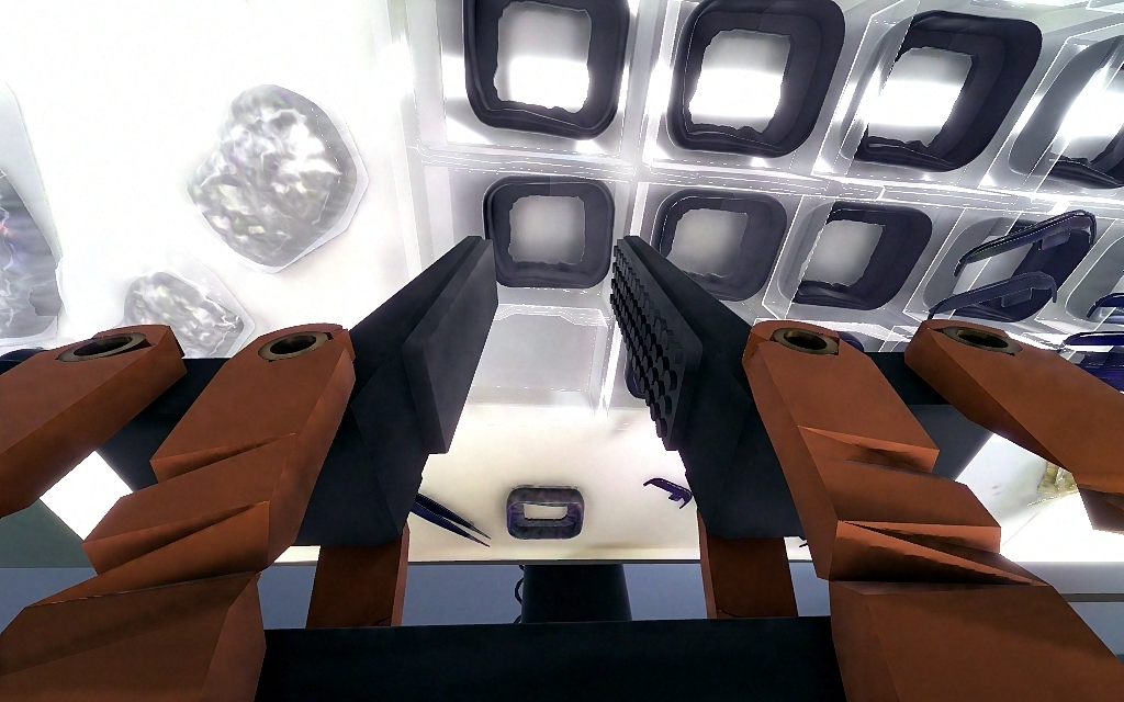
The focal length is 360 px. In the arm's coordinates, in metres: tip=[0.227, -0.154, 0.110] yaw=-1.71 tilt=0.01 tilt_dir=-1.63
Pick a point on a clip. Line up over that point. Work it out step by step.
Clip: at (1059, 236)
Going straight down, the gripper lands at: (552, 231)
Error right in the image ~ 0.192 m
Error up in the image ~ 0.004 m
Image right, in the arm's axes = (cos(yaw), sin(yaw)) = (cos(-1.71), sin(-1.71)) = (-0.139, -0.990)
Image up, in the arm's axes = (-sin(yaw), cos(yaw)) = (0.990, -0.139)
Move = error right * image right + error up * image up = 0.192 * (-0.139, -0.990) + 0.004 * (0.990, -0.139) = (-0.023, -0.191) m
Target = tip + move = (0.227, -0.154) + (-0.023, -0.191) = (0.204, -0.345) m
Distance to move = sqrt((-0.023)**2 + (-0.191)**2) = 0.192 m
Lined up before moving (within 0.02 m)? 0.192 >= 0.02, so no
